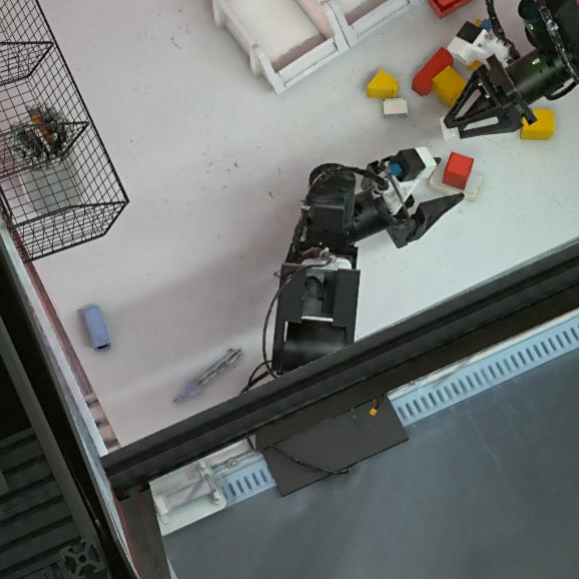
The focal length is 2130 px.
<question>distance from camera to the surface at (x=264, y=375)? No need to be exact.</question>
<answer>The distance between the lens and the surface at (x=264, y=375) is 2.7 m.</answer>
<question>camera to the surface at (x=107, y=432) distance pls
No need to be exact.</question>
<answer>The surface at (x=107, y=432) appears at a camera distance of 2.8 m.</answer>
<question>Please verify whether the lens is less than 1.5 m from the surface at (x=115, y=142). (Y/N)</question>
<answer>N</answer>
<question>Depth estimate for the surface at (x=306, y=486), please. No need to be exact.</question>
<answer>The z-distance from the camera to the surface at (x=306, y=486) is 2.7 m.</answer>
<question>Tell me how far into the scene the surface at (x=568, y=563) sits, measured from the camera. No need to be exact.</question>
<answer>In camera coordinates, the surface at (x=568, y=563) has a depth of 2.7 m.</answer>
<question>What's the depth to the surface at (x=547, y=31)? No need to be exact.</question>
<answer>The depth of the surface at (x=547, y=31) is 2.7 m.</answer>
